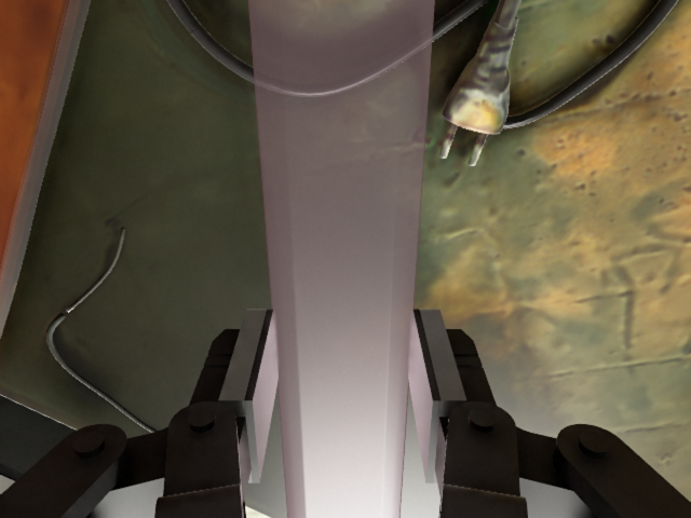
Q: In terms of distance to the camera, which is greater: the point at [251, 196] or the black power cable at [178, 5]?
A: The point at [251, 196].
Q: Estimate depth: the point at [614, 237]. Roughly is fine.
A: Approx. 27 centimeters.
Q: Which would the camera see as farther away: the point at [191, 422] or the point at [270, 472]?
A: The point at [270, 472].
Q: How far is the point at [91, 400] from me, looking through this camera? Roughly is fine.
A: Approx. 35 centimeters.
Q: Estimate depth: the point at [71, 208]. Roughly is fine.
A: Approx. 29 centimeters.
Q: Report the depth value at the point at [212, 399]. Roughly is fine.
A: Approx. 12 centimeters.
